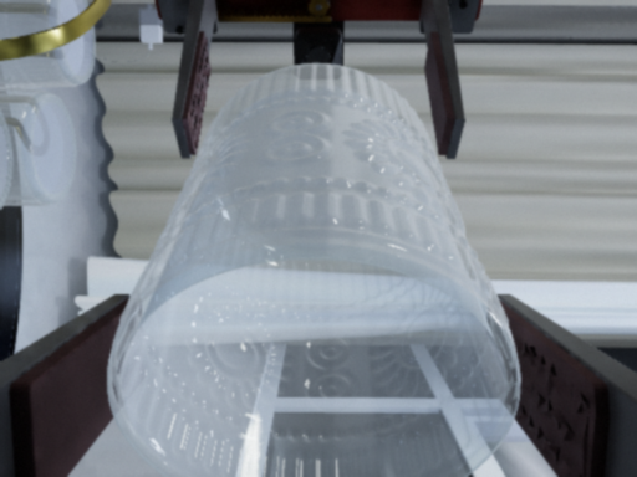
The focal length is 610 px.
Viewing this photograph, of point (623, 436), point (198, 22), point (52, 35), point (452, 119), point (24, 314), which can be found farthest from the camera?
point (24, 314)

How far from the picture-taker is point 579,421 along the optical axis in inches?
3.51

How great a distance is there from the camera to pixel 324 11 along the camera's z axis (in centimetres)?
29.8

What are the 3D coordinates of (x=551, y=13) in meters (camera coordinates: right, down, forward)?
(0.611, -0.591, 1.590)

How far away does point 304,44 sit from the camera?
309mm

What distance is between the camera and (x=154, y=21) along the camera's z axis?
1.712m

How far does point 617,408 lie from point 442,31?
0.202 metres

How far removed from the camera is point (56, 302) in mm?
1796

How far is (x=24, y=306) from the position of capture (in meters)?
1.599

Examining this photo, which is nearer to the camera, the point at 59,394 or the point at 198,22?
the point at 59,394

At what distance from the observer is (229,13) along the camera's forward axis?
30.1cm

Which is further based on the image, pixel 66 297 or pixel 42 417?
pixel 66 297

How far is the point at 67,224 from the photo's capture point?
6.147 ft

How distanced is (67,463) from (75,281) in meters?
1.980

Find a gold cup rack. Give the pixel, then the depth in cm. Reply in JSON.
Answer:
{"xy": [9, 49], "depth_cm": 28.0}

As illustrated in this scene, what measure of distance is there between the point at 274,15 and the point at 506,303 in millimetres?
220

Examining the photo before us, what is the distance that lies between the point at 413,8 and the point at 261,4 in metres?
0.076

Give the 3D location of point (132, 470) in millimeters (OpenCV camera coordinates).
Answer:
(-394, 491, 1286)
